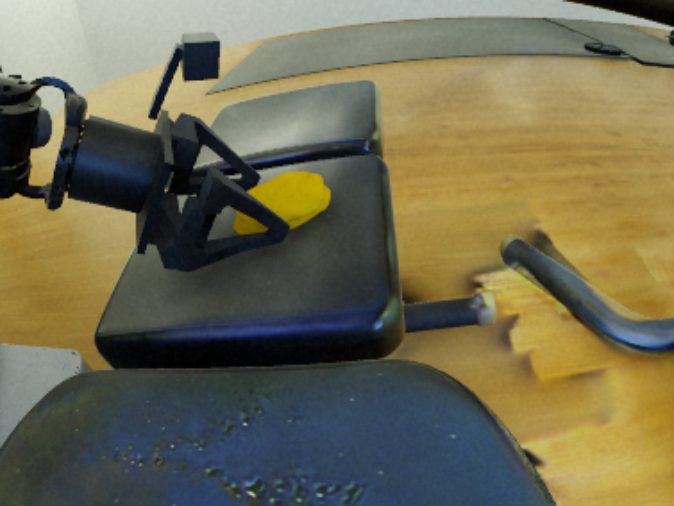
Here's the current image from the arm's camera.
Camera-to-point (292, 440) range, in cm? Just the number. 20.4
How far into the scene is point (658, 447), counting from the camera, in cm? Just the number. 49.6
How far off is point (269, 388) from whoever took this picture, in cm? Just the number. 23.4
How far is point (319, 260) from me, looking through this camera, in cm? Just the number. 30.2
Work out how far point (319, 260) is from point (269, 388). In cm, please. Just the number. 10.2
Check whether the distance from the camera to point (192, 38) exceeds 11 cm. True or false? True
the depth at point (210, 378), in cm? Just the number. 24.7
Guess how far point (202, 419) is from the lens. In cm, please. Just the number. 22.2
